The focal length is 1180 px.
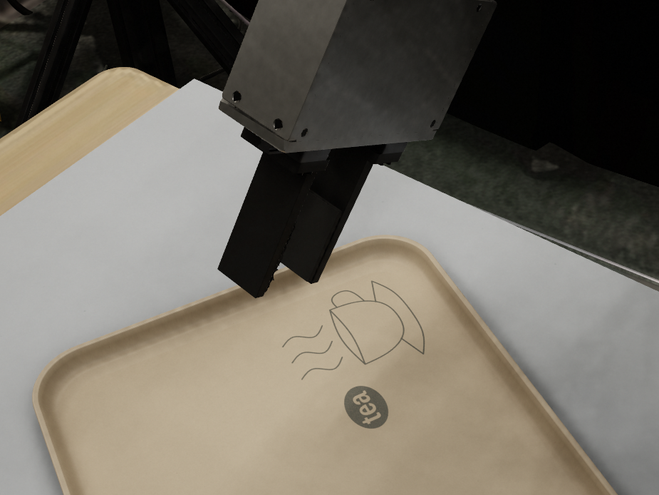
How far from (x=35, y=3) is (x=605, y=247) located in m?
1.281

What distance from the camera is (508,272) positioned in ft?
2.534

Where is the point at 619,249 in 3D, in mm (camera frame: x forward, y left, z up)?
(1710, -422, -4)

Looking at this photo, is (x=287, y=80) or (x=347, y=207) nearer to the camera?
(x=287, y=80)

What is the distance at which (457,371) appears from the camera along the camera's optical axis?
2.331 feet

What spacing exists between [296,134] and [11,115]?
165.2cm

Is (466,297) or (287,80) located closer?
(287,80)

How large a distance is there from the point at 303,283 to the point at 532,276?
15.0 cm

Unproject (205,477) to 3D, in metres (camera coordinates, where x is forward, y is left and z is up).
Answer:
(0.671, 0.071, -0.131)

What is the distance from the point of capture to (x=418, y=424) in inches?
26.96

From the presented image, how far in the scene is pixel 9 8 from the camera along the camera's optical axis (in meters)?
2.353

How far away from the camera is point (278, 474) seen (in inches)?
26.29

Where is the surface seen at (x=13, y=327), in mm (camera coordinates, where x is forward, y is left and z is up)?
(776, 208, -52)

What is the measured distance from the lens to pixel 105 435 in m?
0.699

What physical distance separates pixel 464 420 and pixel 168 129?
364 mm

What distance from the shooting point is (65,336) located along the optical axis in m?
0.766

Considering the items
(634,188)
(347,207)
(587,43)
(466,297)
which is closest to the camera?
(347,207)

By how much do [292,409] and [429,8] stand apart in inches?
10.24

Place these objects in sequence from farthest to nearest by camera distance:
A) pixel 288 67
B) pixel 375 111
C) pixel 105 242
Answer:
1. pixel 105 242
2. pixel 375 111
3. pixel 288 67

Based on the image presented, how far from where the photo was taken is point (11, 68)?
2191 mm

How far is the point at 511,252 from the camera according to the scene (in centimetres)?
78.5

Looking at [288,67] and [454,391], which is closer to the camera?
[288,67]

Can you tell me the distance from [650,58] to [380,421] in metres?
0.973
